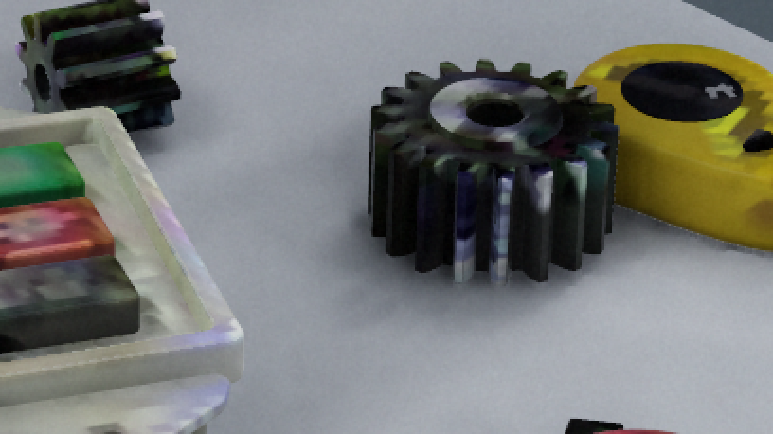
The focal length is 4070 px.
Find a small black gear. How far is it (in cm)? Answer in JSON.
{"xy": [63, 72], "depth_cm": 83.8}
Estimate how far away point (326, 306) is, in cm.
80.8
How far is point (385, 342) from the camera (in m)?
0.797
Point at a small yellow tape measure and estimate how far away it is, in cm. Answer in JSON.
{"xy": [701, 156], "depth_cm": 83.0}
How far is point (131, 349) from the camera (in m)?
0.657
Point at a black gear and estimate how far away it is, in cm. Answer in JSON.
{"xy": [550, 188], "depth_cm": 80.7}
